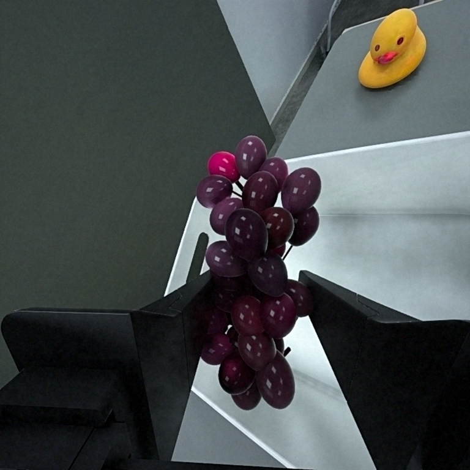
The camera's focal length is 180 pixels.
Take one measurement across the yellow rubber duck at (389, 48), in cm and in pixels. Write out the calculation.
Actual span ≈ 6.3 cm
Edge pixels: (371, 41), (420, 61)
Apparent span = √((420 − 371)² + (61 − 41)²) = 53 px
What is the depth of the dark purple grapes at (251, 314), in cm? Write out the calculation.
Actual span ≈ 13.1 cm
Edge pixels: (246, 410), (261, 139)
Apparent span = √((261 − 246)² + (410 − 139)²) = 271 px
Depth = focal length × actual span / apparent span = 180 × 13.1 / 271 = 8.7 cm
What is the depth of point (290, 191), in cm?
8.0
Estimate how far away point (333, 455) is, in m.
0.107
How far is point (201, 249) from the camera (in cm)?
120.5
